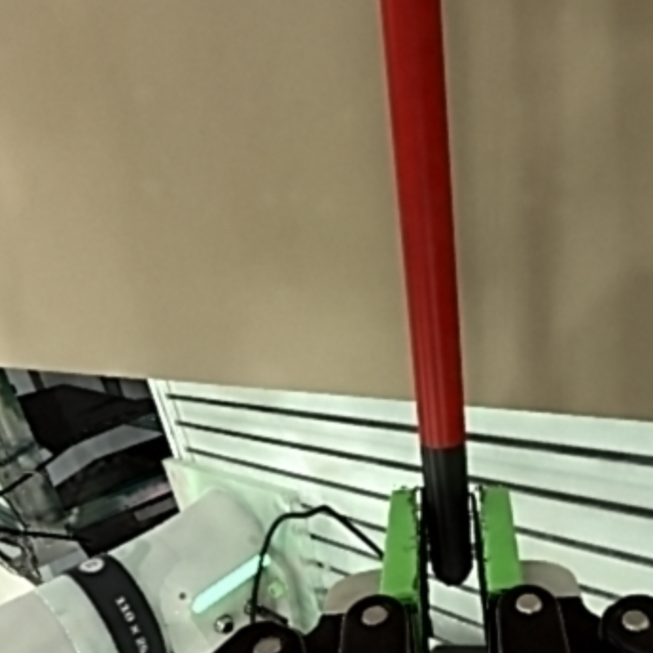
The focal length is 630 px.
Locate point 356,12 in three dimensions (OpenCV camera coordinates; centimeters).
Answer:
(1.1, -7.7, 17.9)

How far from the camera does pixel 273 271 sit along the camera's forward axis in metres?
0.24

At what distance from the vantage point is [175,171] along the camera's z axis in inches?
10.66

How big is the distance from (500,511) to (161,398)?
63.0 centimetres

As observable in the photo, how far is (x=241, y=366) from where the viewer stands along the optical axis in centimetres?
27.5

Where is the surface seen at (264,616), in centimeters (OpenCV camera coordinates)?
(-5.8, 27.3, 58.0)

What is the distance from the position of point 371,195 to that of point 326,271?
3.4 centimetres

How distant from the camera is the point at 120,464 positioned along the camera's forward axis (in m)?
1.72

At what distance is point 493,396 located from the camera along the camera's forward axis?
17.0 centimetres

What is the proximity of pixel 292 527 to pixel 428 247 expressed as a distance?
1.547ft

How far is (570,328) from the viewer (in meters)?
0.15

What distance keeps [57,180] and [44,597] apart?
35.4 cm

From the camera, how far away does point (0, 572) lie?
179.1cm

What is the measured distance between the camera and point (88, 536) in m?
1.67

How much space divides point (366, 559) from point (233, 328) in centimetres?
30.8

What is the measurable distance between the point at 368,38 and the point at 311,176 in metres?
0.04

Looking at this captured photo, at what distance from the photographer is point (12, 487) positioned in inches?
59.38

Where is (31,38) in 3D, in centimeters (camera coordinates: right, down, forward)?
(-11.6, -11.5, 33.1)
